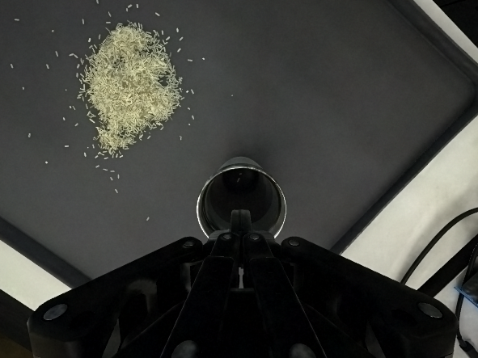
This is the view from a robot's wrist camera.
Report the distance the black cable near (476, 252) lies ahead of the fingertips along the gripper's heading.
Roughly 5.5 in ahead of the tips.

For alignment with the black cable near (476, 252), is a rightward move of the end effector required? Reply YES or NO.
YES.

